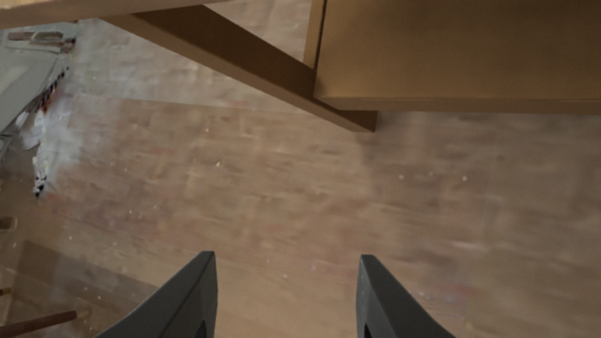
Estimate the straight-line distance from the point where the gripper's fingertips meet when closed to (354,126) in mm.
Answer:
1046

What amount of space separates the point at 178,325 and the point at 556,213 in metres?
1.019

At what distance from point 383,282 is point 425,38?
2.708ft

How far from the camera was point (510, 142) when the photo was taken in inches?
40.83

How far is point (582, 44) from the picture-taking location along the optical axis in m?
0.737

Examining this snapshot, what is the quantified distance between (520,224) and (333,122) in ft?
1.391

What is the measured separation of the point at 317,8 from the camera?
1.011m

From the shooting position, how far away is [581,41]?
738 mm

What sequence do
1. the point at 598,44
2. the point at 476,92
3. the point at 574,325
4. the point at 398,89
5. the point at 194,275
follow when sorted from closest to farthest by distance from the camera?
the point at 194,275, the point at 598,44, the point at 476,92, the point at 398,89, the point at 574,325

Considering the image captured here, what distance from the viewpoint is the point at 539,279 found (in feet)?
3.195

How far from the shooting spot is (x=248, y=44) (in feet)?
2.651

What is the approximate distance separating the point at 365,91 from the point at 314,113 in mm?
178

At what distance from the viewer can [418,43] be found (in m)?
0.871

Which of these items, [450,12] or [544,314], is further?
[544,314]

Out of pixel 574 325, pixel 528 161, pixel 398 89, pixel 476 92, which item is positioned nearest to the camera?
pixel 476 92

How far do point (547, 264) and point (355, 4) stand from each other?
58.7cm

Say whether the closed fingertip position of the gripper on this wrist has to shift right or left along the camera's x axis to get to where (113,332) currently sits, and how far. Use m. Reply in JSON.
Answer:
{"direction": "left", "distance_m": 0.024}

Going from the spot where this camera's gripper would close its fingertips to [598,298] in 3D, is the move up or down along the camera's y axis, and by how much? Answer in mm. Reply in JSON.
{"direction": "down", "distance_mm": 201}

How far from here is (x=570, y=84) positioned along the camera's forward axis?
73.8 centimetres

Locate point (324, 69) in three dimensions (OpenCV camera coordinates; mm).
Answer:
(43, -181, 963)

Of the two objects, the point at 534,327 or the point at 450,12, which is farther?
the point at 534,327

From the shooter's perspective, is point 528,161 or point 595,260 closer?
point 595,260

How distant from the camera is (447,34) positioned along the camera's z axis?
0.846 meters

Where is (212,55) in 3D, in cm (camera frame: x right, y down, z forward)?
(-12.4, -16.0, 74.8)

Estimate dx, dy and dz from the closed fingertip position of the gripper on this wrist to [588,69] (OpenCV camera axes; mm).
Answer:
(398, -160, 611)

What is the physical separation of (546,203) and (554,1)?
388 mm

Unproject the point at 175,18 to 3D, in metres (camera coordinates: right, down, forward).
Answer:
(-0.161, -0.194, 0.684)
